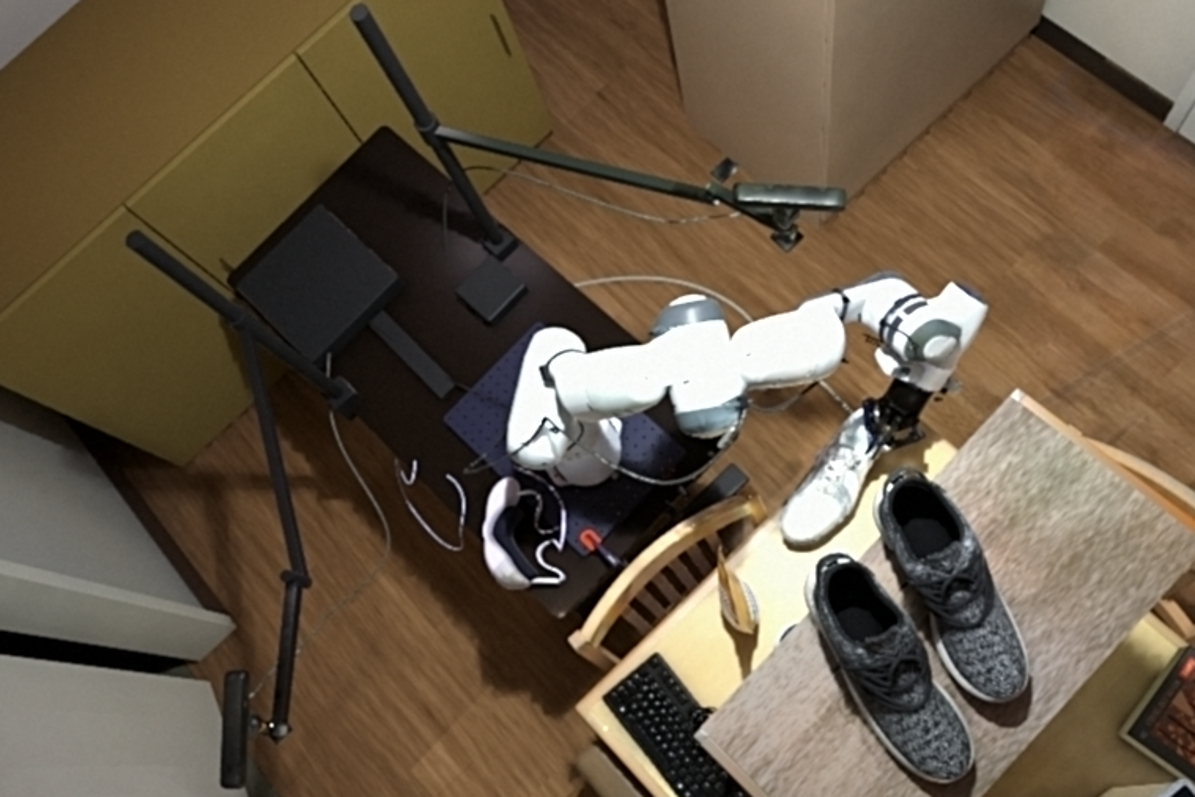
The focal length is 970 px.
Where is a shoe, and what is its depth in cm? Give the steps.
Location: (928, 725)
Opposite edges: (823, 556), (944, 782)
Size in pixels = √((944 − 823)² + (782 − 556)²) = 256 px
Physical size ≈ 29.8 cm
Depth = focal length × physical size / size in pixels = 970 × 29.8 / 256 = 112.9 cm
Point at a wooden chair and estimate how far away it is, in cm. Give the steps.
Location: (622, 586)
Opposite edges: (582, 655), (752, 488)
Size in pixels = √((752 − 582)² + (655 − 488)²) = 238 px
Physical size ≈ 45.9 cm
Depth = focal length × physical size / size in pixels = 970 × 45.9 / 238 = 187.1 cm
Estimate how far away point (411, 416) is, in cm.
215.8
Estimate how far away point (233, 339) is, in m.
2.783
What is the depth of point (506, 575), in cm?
196.1
